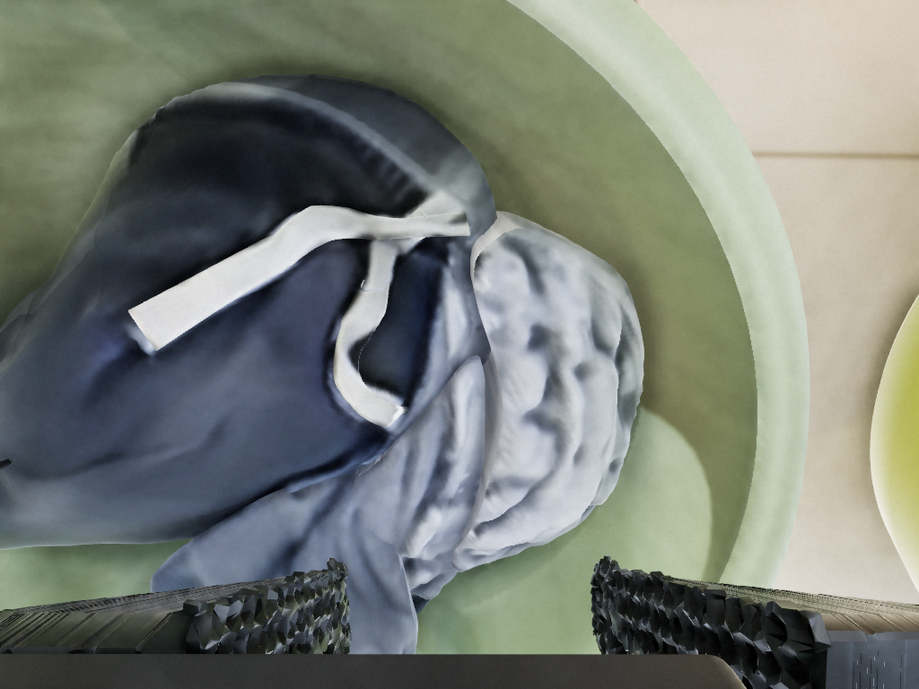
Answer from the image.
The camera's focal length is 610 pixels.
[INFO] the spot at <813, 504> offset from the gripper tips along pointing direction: 24 cm
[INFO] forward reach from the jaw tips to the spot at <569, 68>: 6 cm
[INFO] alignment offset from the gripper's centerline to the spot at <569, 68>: right 3 cm / up 13 cm
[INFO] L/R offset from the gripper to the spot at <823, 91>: right 17 cm
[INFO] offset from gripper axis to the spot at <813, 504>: right 21 cm / down 6 cm
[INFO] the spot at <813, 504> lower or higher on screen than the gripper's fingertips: higher
